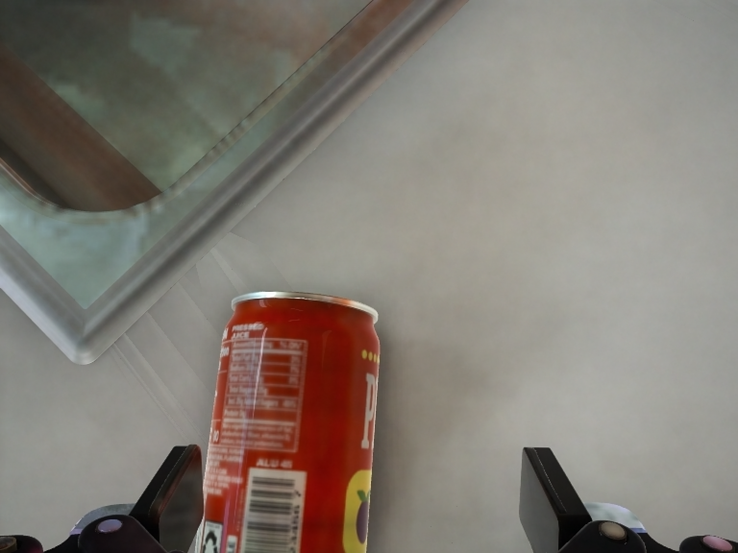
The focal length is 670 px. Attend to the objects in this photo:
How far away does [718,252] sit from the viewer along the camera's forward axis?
284 mm

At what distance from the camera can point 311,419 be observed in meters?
0.21

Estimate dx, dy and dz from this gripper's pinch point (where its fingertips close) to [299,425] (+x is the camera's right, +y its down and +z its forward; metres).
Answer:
(-0.020, -0.006, 0.016)

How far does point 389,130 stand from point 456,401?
12.1 cm

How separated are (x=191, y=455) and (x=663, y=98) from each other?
25.4cm

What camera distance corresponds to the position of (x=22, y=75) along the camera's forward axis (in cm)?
42.6

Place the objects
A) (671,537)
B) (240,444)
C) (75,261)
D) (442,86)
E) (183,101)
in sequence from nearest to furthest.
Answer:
(240,444), (671,537), (75,261), (442,86), (183,101)

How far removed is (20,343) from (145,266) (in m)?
0.06

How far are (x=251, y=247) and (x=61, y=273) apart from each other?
78mm

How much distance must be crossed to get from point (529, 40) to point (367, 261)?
129 mm

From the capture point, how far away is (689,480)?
26.0 centimetres

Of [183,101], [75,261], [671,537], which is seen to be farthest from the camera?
[183,101]

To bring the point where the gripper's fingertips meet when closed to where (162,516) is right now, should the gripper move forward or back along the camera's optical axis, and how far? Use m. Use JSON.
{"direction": "back", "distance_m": 0.048}

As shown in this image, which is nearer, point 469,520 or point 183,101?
point 469,520

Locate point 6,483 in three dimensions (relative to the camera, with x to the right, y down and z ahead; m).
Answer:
(-0.140, 0.080, 0.259)

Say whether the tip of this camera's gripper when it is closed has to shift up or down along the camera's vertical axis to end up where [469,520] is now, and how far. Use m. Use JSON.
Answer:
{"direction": "down", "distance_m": 0.041}

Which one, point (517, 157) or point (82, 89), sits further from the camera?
point (82, 89)

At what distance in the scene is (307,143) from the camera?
29.4cm

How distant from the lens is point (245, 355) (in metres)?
0.22

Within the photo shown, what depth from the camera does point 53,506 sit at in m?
0.26

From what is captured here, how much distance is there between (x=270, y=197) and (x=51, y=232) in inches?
3.65

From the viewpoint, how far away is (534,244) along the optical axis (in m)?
0.28

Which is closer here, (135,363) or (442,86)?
(135,363)

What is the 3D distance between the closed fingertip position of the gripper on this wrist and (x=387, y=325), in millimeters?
88

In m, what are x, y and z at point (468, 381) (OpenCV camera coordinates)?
(0.040, 0.042, 0.269)

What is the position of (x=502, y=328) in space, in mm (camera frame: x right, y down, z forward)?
(54, 21, 275)

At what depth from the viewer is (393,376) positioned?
0.885ft
